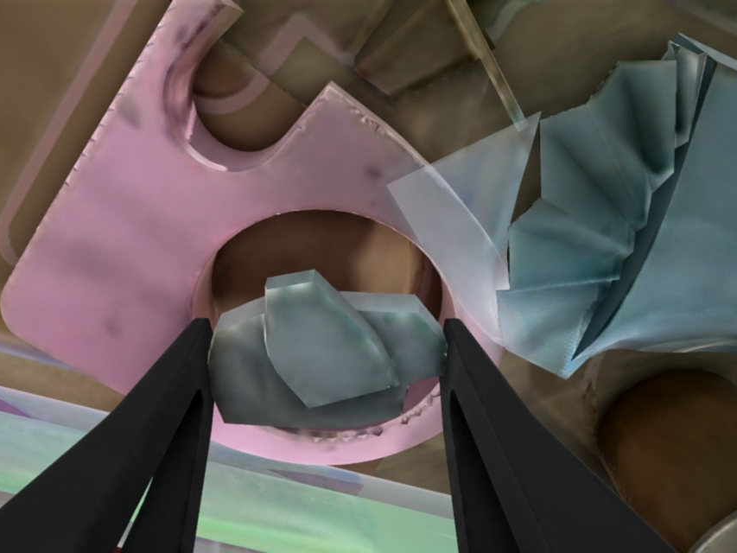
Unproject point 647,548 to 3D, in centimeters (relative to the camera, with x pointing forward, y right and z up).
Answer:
(6.3, 3.3, -3.2)

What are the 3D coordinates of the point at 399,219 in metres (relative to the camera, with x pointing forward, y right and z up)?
(0.122, 0.007, 0.013)

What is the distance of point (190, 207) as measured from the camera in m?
0.118

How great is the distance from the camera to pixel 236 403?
115mm

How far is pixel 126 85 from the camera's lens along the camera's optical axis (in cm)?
10.7

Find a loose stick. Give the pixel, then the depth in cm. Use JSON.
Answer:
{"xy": [467, 17], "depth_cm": 11.4}

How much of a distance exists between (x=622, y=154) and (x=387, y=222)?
0.168 ft

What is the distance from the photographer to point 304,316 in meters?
0.099

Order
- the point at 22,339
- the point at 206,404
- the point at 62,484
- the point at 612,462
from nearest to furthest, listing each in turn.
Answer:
the point at 62,484 → the point at 206,404 → the point at 22,339 → the point at 612,462

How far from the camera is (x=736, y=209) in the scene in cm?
11.4

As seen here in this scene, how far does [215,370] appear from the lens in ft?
0.364

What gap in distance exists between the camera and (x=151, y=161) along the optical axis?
0.114 meters

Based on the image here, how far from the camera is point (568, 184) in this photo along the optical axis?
113mm

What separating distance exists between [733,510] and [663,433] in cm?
2.9

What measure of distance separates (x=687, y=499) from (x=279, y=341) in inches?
4.53

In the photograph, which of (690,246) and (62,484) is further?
(690,246)

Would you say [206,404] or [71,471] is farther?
[206,404]

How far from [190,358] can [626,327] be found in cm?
9.9
